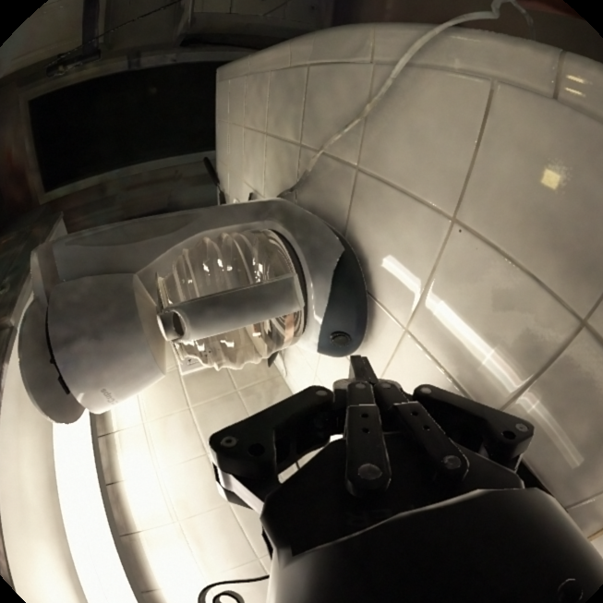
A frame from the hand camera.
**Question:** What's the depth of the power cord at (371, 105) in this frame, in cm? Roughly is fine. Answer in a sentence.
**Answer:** The power cord at (371, 105) has a depth from the camera of 18cm.

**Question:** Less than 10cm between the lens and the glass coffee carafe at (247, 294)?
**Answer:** Nope.

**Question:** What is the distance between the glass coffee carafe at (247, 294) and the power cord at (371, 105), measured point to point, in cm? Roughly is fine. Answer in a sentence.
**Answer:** The actual distance between the glass coffee carafe at (247, 294) and the power cord at (371, 105) is close to 18cm.

